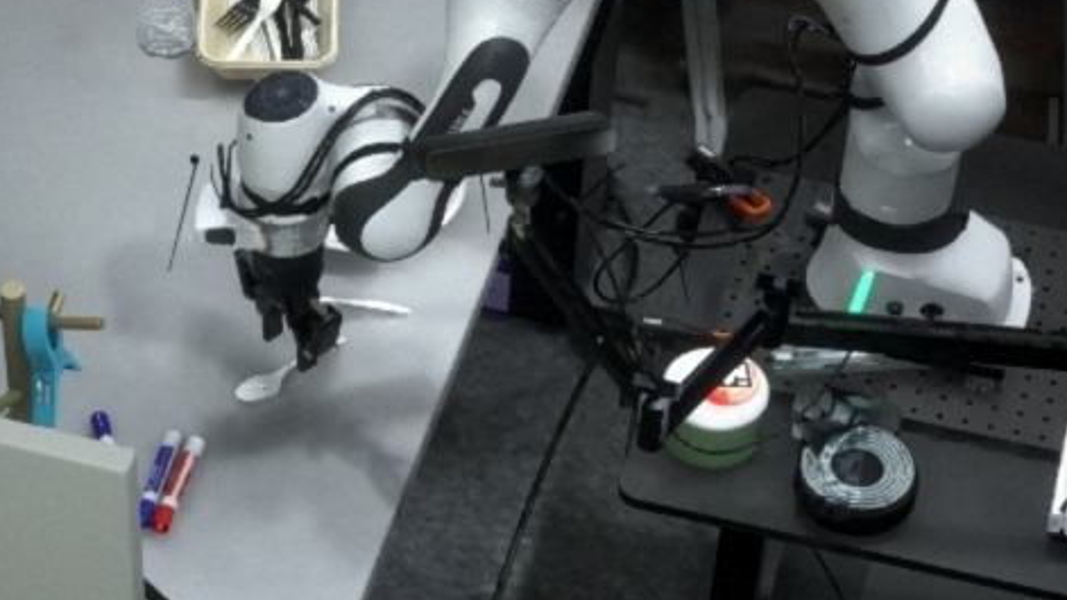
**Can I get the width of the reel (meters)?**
around 0.12 m

